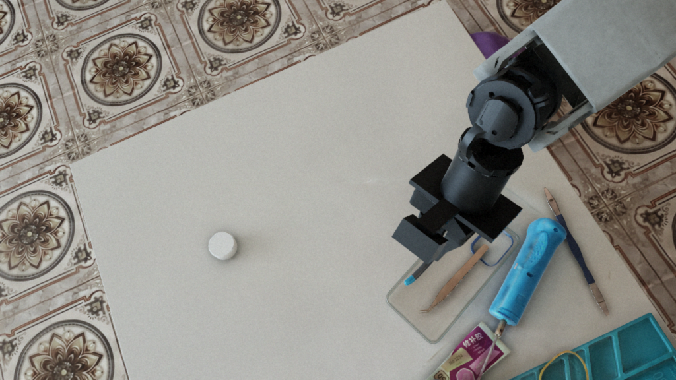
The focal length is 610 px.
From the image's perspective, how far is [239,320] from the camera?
75.1 cm

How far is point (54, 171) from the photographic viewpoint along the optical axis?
1766 mm

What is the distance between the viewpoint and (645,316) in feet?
2.256

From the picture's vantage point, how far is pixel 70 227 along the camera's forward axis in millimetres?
1688

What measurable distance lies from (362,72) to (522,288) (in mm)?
374

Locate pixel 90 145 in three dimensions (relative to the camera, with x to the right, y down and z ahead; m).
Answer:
(-0.718, -0.129, 1.784)

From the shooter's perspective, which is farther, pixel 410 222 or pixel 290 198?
pixel 290 198

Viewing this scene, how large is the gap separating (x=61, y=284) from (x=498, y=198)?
135.6cm

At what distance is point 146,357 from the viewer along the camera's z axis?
74.8 cm

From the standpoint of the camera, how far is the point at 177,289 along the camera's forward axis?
2.551 ft

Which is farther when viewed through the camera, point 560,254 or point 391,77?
point 391,77

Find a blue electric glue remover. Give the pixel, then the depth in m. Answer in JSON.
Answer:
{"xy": [511, 289], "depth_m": 0.690}

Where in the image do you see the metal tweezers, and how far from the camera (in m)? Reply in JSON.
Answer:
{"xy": [455, 282], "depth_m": 0.726}

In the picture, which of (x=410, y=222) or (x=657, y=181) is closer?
(x=410, y=222)

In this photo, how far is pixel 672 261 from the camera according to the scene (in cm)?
145.1

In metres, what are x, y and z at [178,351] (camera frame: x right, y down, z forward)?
(-0.194, 0.196, 0.746)

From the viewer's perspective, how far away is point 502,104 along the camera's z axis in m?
0.512

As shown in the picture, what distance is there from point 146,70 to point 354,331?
1389 millimetres

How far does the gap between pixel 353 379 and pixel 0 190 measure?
145.9 cm
